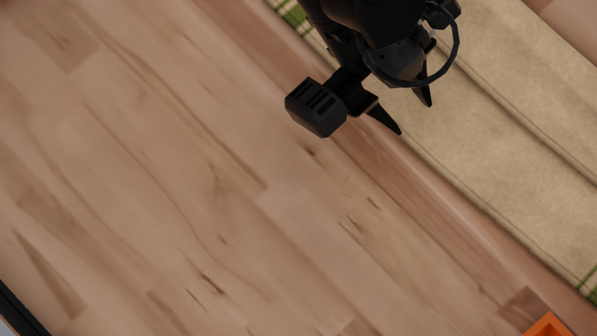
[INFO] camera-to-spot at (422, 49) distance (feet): 6.7
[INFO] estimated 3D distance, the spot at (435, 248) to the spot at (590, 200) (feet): 0.5
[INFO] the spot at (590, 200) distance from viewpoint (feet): 6.9
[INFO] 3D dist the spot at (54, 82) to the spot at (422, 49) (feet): 1.2
